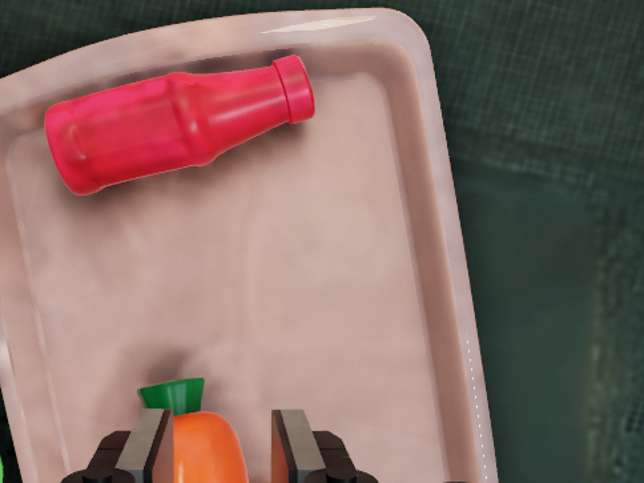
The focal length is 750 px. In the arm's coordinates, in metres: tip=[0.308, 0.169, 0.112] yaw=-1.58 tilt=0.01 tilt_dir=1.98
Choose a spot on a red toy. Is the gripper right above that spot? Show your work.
Red toy: at (265, 100)
Spot straight below the gripper: (227, 358)
Gap right in the picture ≈ 0.011 m
Gap up in the picture ≈ 0.082 m
Picture right, in the arm's axes = (cos(yaw), sin(yaw)) = (cos(-1.58), sin(-1.58)) = (-0.009, -1.000)
Picture up, in the arm's axes = (-sin(yaw), cos(yaw)) = (1.000, -0.009)
Move = gap right * picture right + gap up * picture up = 0.011 * (-0.009, -1.000) + 0.082 * (1.000, -0.009) = (0.082, -0.012) m
Goal = tip + move = (0.308, 0.169) + (0.082, -0.012) = (0.390, 0.157) m
Length of the move = sqrt(0.082^2 + (-0.012)^2) = 0.083 m
Lined up (within 0.02 m)? 0.083 >= 0.02, so no
